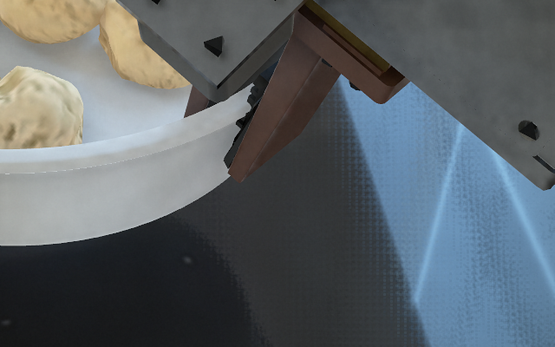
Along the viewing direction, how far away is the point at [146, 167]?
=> Around 0.30 m.
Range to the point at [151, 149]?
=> Around 0.29 m.
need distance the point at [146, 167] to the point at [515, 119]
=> Around 0.10 m.
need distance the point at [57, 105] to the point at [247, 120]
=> Around 0.06 m.
